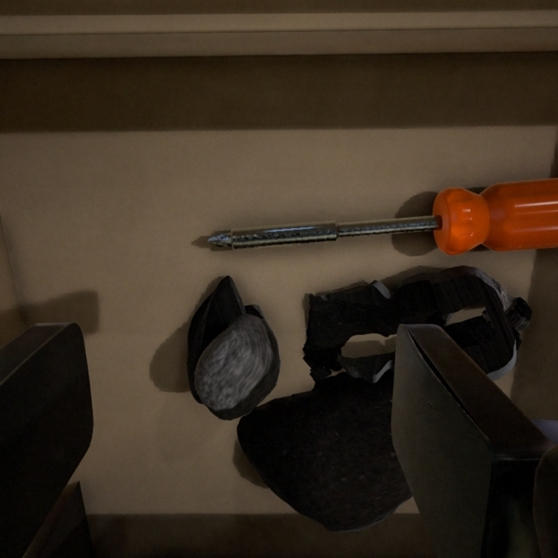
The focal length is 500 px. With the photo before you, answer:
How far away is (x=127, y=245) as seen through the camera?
0.24m

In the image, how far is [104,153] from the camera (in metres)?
0.22

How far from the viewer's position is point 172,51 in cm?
18.0

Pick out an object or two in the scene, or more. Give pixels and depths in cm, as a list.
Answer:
- orange screwdriver [453, 224]: 20.7 cm

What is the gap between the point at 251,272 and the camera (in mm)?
244

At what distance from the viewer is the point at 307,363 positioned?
0.26 m

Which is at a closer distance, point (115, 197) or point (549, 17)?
point (549, 17)

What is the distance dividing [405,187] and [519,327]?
89 millimetres

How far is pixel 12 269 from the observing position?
9.53 inches

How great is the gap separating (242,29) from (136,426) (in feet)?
0.73

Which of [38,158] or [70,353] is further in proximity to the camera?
[38,158]

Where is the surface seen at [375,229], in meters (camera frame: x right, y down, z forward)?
(0.043, -0.022, 0.218)

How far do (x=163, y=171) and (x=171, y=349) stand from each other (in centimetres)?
9.2

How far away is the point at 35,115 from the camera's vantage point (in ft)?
0.71

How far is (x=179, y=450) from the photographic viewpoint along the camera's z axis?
0.28 metres

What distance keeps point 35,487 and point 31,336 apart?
21 mm

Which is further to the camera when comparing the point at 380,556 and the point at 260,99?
the point at 380,556

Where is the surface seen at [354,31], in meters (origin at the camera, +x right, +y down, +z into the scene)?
(0.019, -0.062, 0.124)
